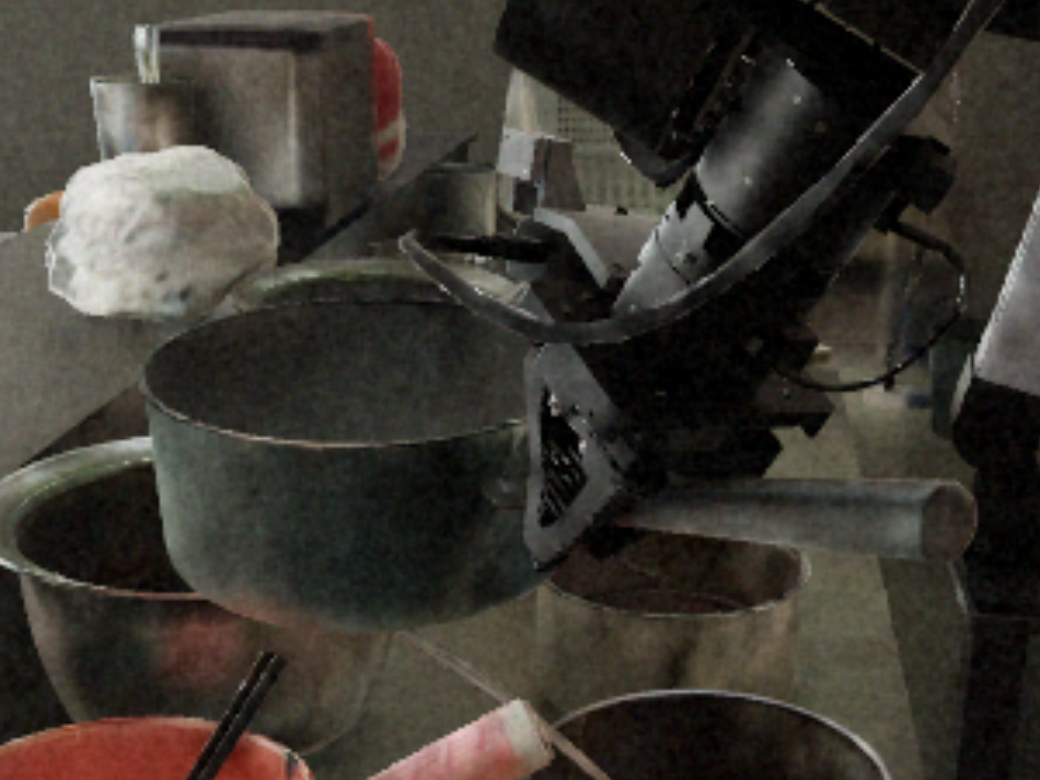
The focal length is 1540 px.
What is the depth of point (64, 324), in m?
1.351
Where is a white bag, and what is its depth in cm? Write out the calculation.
Pixel: (154, 230)
Endpoints: (52, 234), (276, 234)
Size in the image = 276 - 52 = 224 px
True size: about 20.5 cm
Depth = focal length * true size / size in the image = 1540 * 20.5 / 224 = 140.9 cm
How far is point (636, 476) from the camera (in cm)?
50.1
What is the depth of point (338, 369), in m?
0.736
